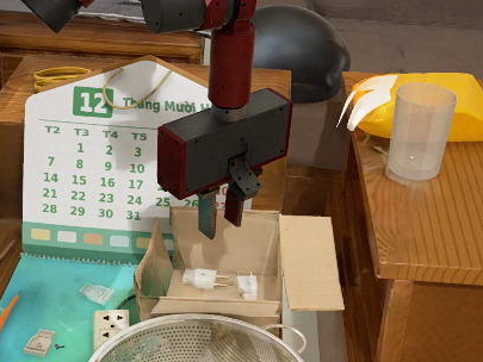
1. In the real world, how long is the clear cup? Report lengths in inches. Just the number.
5.2
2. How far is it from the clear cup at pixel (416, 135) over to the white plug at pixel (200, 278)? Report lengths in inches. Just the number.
13.5
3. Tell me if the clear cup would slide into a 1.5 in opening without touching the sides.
no
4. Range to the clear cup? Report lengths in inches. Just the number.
45.6
